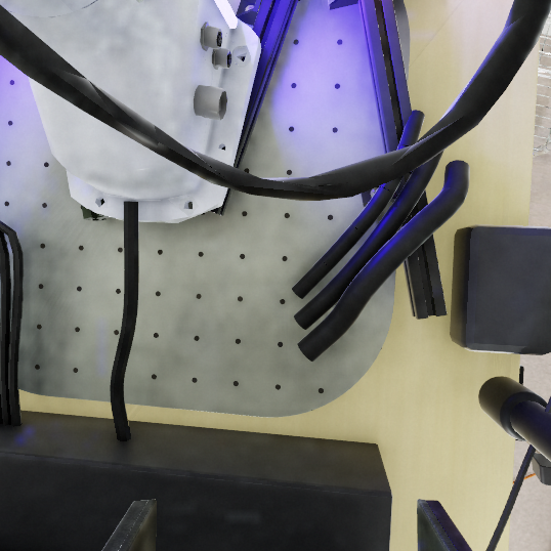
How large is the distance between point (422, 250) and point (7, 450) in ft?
1.255

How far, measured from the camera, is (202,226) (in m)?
0.392

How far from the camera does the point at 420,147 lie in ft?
0.221

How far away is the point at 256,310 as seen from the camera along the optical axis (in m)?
0.389

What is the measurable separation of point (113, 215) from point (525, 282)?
13.68 inches

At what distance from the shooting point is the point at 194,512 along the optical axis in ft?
1.055

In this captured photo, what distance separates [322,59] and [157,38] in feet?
0.577

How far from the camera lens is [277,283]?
386mm

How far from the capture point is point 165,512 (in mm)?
324

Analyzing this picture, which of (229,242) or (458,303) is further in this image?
(229,242)

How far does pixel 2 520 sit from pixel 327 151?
41.3 centimetres

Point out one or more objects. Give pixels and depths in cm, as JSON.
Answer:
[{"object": "small computer", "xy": [491, 259], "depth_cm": 32.6}]

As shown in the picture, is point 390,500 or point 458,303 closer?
point 390,500

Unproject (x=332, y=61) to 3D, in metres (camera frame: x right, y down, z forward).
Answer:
(0.053, -0.198, 0.372)

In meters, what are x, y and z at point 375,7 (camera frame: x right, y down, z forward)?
(0.088, -0.234, 0.349)

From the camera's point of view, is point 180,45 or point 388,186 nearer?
point 180,45

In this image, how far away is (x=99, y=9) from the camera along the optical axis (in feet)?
0.726

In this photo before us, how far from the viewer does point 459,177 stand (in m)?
0.328
